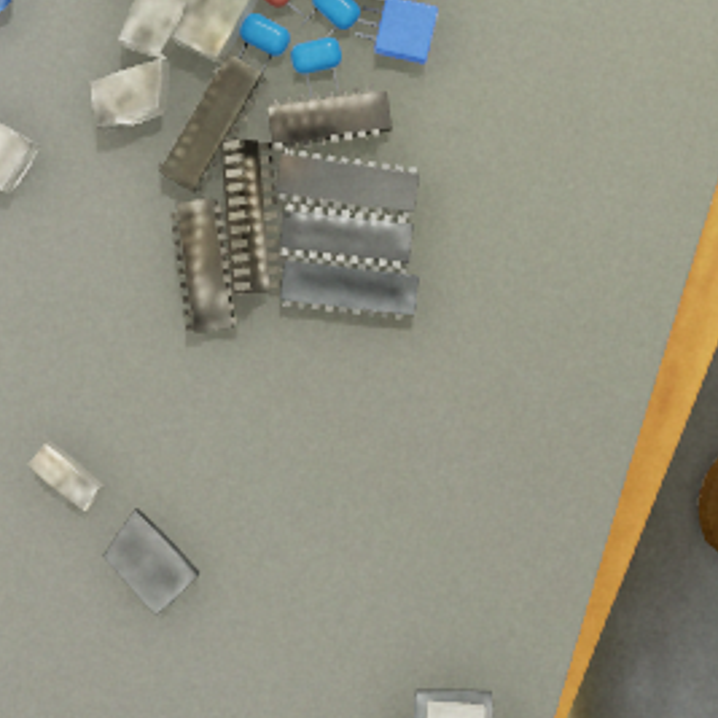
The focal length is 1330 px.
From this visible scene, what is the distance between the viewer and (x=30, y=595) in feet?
0.821

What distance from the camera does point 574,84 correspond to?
242mm

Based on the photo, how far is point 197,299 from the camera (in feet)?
0.797

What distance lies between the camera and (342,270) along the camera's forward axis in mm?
240

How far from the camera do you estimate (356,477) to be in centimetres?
24.7

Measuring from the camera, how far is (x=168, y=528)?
0.249 m

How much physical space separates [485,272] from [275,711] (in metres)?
0.089

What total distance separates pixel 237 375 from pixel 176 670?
0.055 m

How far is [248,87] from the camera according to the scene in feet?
0.785

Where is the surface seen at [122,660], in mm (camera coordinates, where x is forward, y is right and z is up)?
(250, -43, -55)

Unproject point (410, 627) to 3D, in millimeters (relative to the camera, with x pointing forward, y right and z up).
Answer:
(247, 9, -49)

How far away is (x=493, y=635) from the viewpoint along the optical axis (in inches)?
9.72

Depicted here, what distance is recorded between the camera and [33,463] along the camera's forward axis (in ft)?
0.804

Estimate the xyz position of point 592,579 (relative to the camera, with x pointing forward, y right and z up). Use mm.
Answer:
(246, 42, -40)

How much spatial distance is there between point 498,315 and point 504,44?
0.164 ft
